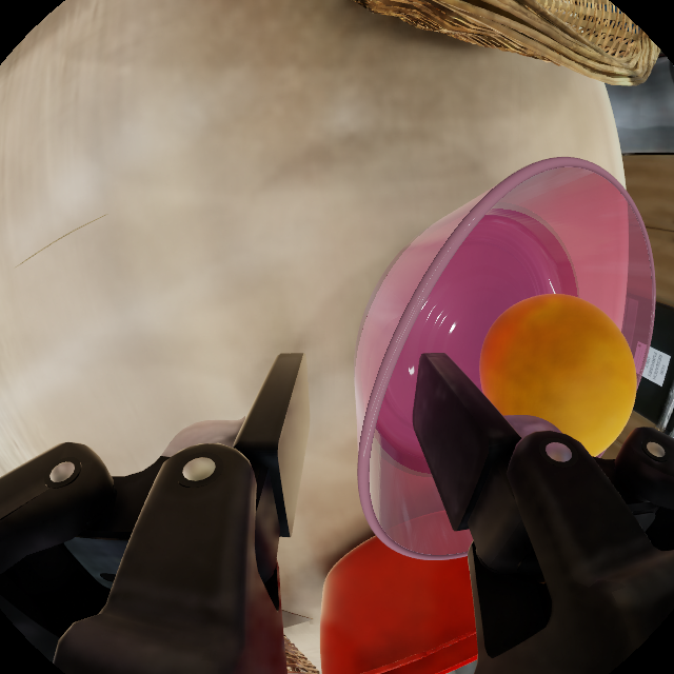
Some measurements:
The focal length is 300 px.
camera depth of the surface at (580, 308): 2.7 inches
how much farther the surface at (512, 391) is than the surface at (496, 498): 1.6 inches
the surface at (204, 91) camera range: 2.3 inches
